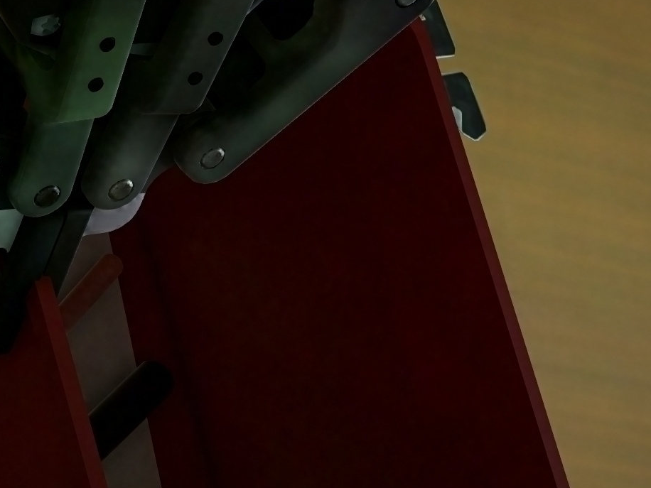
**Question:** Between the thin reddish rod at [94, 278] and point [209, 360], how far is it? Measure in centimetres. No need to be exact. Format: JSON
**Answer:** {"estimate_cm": 4}

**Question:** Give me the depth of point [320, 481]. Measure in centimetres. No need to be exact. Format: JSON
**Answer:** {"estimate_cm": 65}

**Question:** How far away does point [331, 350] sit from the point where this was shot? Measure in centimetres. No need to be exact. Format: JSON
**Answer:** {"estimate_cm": 65}

